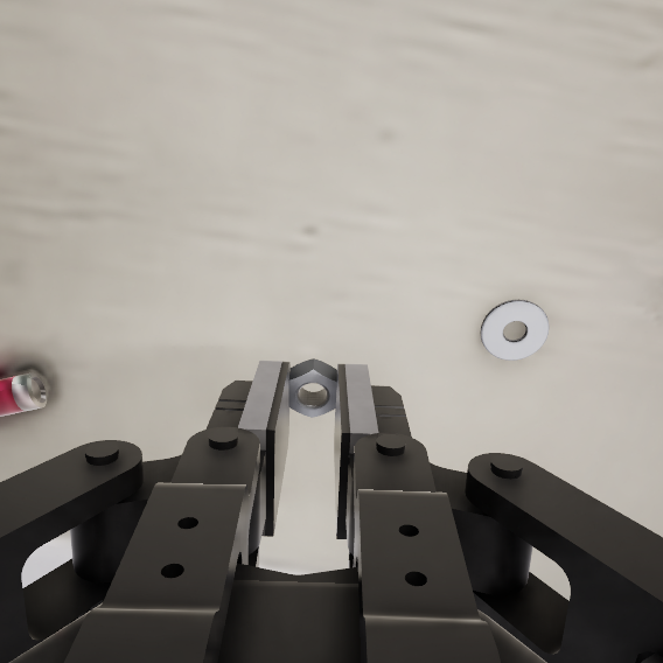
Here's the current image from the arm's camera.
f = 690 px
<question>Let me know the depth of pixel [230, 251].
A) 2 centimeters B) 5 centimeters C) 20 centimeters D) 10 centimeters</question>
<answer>C</answer>
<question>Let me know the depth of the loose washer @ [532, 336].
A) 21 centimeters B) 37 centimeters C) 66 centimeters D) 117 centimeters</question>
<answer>A</answer>
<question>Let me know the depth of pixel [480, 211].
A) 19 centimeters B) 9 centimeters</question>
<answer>A</answer>
